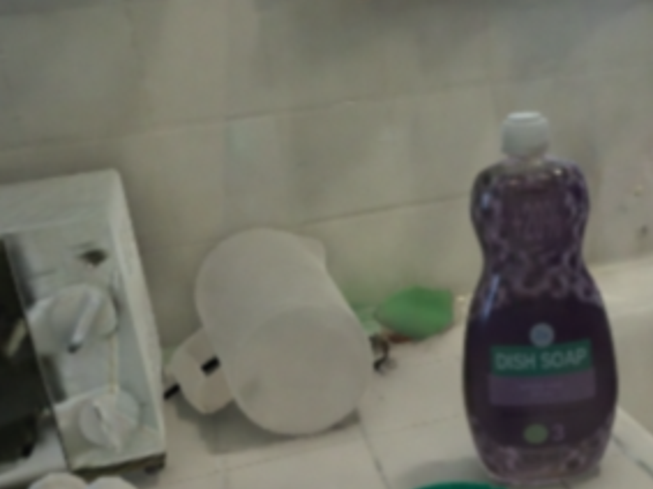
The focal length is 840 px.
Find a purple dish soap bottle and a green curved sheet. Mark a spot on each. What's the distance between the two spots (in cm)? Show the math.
Purple dish soap bottle: at (522, 199), depth ≈ 49.4 cm
Green curved sheet: at (428, 305), depth ≈ 84.3 cm
Difference in the image plane ≈ 8.7 cm
Depth difference = 84.3 − 49.4 = 34.9 cm
Straight-line distance = √(difference in the image plane² + depth difference²) = √(8.7² + 34.9²) = 36.0 cm
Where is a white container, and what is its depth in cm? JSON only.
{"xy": [266, 296], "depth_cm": 64.6}
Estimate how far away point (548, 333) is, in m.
0.522
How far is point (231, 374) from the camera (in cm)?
62.6
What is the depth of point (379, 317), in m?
0.797
